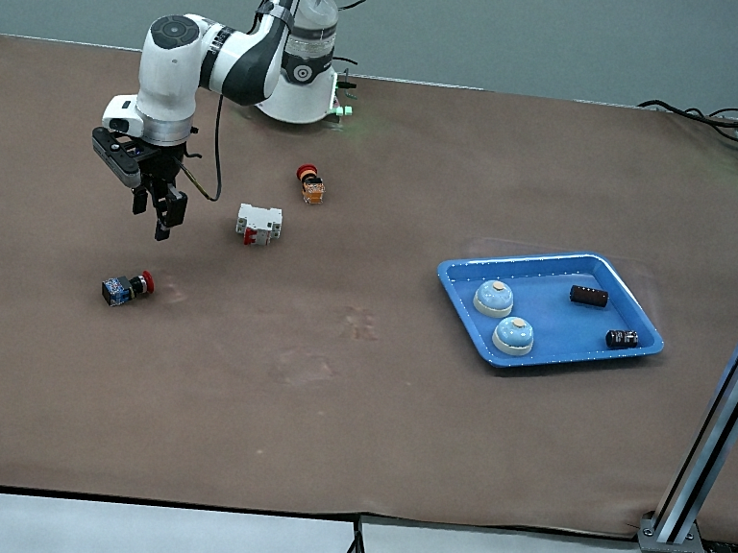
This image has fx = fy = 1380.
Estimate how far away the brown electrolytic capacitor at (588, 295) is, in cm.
226.5
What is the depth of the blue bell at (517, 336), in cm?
231.2
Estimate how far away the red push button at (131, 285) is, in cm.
225.6
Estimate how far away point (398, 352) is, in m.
2.252
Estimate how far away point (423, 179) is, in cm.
264.3
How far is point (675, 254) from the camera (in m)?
2.565
